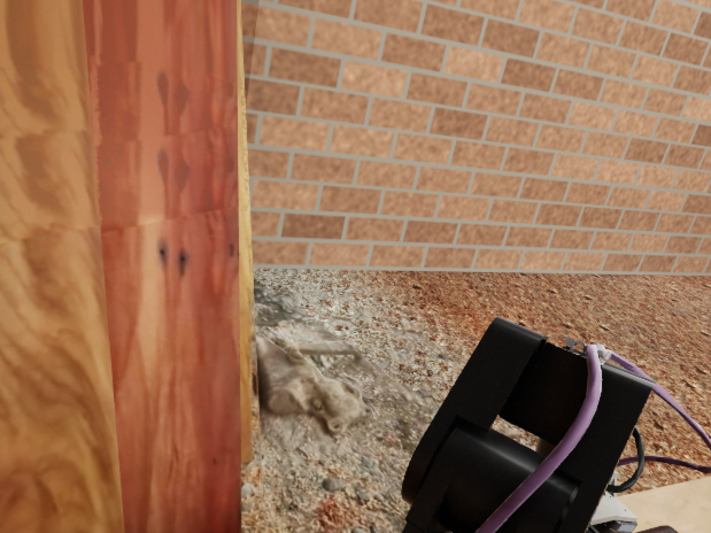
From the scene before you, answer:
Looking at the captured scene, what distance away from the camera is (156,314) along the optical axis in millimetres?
809

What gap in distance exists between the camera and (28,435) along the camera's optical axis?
645mm

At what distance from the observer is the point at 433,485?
315 millimetres

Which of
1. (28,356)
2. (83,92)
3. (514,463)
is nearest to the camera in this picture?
(514,463)

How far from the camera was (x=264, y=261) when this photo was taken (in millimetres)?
1995

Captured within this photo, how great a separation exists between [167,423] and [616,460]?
0.651 metres

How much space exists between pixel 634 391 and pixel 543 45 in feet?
6.762

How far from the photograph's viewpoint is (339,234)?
2079mm

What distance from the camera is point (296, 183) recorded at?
6.341 ft

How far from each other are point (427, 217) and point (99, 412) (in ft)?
5.472

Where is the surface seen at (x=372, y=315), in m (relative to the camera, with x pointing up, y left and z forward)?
(-0.151, -0.052, 1.820)

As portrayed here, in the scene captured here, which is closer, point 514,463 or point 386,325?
point 514,463

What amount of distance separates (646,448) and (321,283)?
104.7 cm

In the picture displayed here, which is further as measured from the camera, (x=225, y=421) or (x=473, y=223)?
(x=473, y=223)

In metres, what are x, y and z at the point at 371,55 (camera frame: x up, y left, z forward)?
(0.657, -0.049, 1.872)

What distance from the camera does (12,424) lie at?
63.9 cm

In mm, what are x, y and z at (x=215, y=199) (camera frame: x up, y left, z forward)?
(98, 205, 856)

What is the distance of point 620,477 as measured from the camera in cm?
129.8

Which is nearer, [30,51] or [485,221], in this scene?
[30,51]

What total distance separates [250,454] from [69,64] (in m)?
0.588

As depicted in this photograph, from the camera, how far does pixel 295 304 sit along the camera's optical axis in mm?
1768

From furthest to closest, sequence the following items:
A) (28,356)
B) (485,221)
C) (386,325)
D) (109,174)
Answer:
(485,221) → (386,325) → (109,174) → (28,356)

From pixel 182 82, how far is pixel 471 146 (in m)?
1.487
